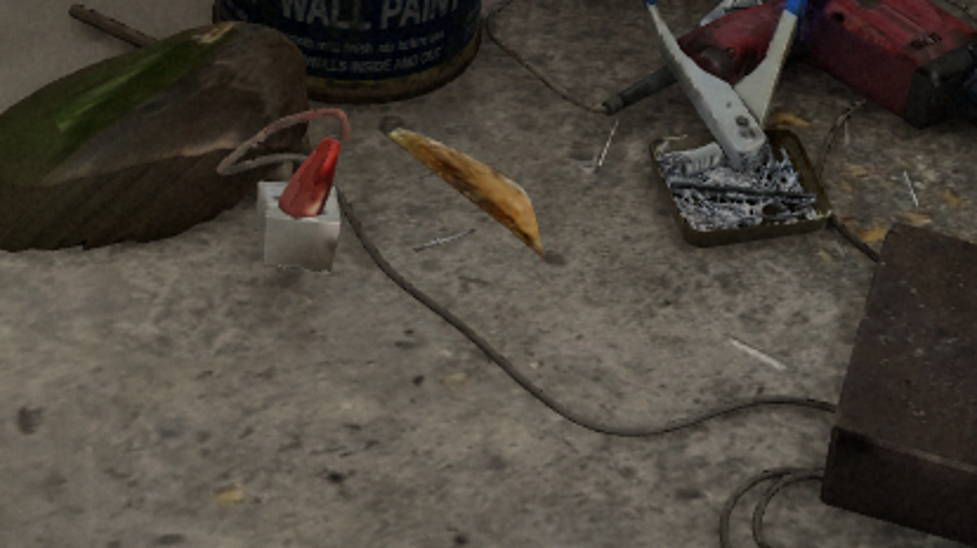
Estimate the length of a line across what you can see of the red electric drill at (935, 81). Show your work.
Physical size ~ 8.6 cm
Edges: (915, 128), (962, 21)
Size in the image = sqrt((962 - 915)**2 + (128 - 21)**2) = 117 px
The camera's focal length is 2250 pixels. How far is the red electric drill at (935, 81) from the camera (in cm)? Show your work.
Depth = focal length * physical size / size in the image = 2250 * 8.6 / 117 = 165.4 cm
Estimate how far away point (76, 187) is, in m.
1.416
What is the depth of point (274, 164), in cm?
146.4
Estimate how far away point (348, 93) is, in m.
1.579
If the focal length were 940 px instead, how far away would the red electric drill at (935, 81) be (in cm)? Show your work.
Depth = focal length * physical size / size in the image = 940 * 8.6 / 117 = 69.1 cm
